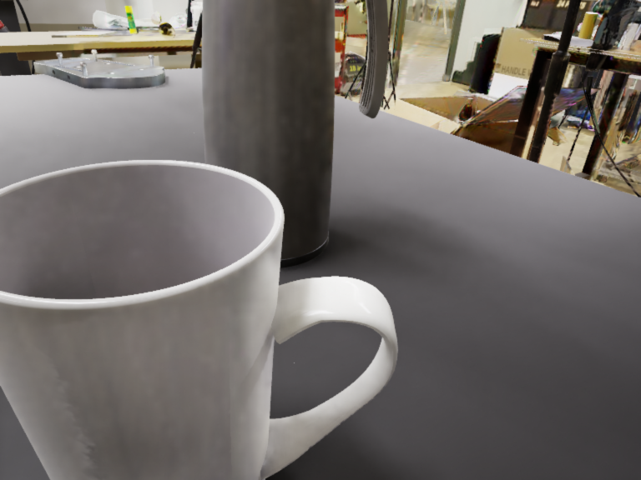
I'd like the distance from the camera to the white mug near (102, 253).
16.2 centimeters
Is the metal mounting plate near (113, 75) further away from the camera than the point at (568, 424)? Answer yes or no.
yes
depth of the point at (143, 278)
17.5 centimeters
How much distance separates the camera from the point at (494, 402)?
23.4 centimeters
How do the point at (397, 171) and the point at (312, 121) compare, which is closer to the camera?
the point at (312, 121)
Compare the point at (1, 373) with the point at (551, 291): which one is closer to the camera?
the point at (1, 373)
I want to know how far the metal mounting plate near (113, 75) is from the white mug near (102, 253).
81.3 centimeters
